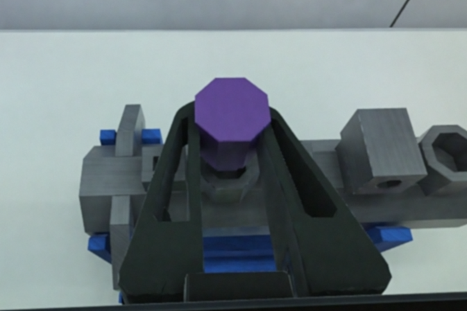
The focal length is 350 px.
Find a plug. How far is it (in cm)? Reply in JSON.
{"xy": [225, 102], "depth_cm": 10.9}
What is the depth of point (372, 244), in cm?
7.4
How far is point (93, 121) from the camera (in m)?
0.302
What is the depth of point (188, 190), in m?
0.088
